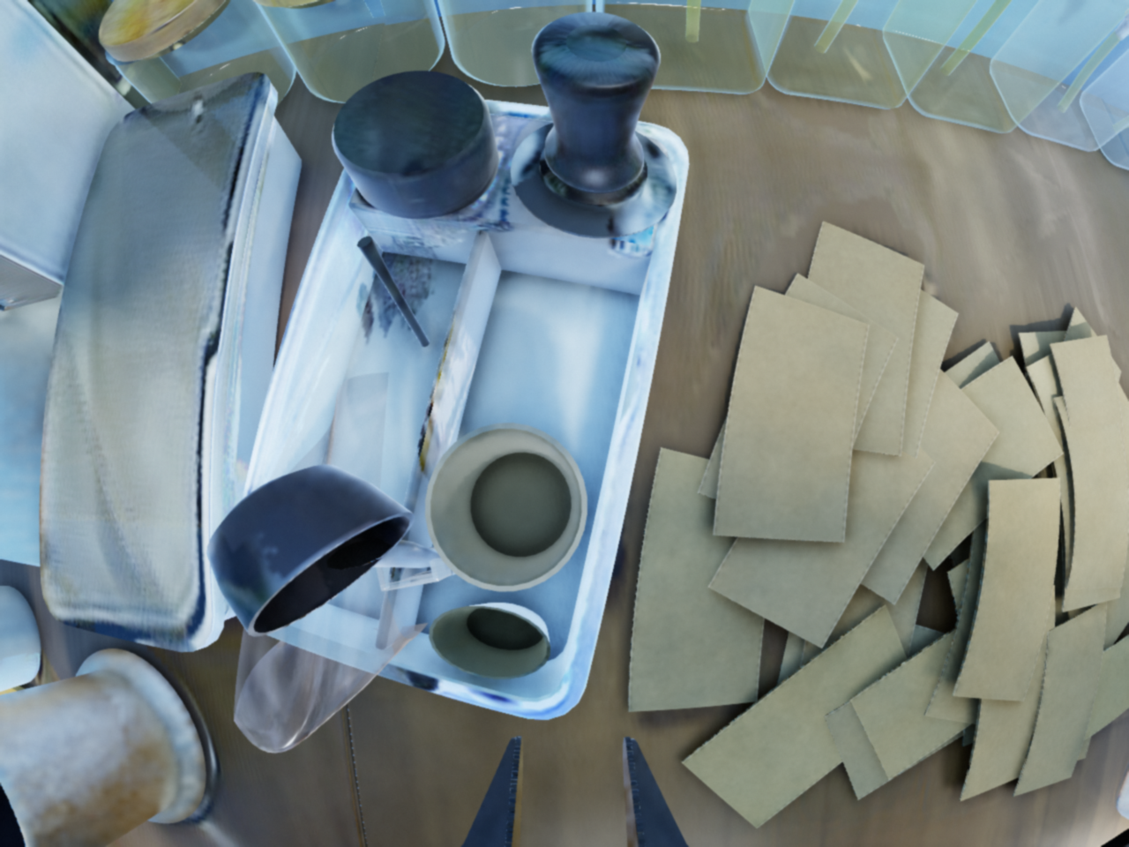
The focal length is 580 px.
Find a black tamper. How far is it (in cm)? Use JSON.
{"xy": [582, 144], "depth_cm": 17.8}
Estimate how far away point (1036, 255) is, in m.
0.271
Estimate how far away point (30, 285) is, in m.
0.206
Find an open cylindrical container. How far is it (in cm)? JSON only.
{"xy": [522, 483], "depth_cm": 24.4}
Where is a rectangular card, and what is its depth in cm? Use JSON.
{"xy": [1108, 481], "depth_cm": 22.7}
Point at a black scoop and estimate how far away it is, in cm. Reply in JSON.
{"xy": [272, 543], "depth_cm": 9.6}
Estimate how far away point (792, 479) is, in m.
0.244
